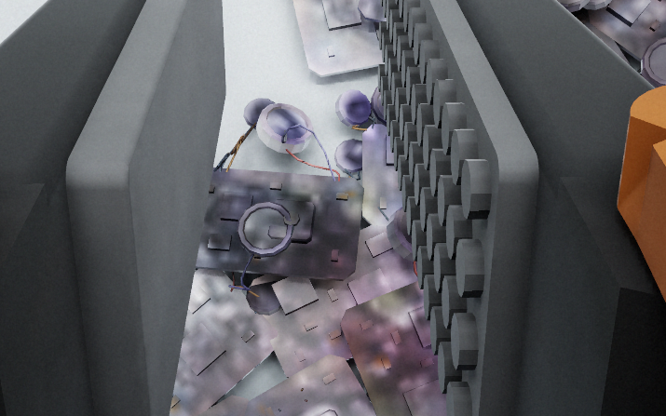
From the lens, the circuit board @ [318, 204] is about 140 millimeters away.
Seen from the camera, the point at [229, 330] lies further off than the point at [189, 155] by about 61 millimeters.
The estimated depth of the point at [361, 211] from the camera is 144 millimeters.
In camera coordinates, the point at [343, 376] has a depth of 134 millimeters.
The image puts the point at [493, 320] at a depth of 53 millimeters.
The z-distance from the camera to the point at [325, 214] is 139 millimeters.
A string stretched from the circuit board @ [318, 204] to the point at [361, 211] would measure 8 millimeters.
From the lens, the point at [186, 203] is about 73 millimeters away.
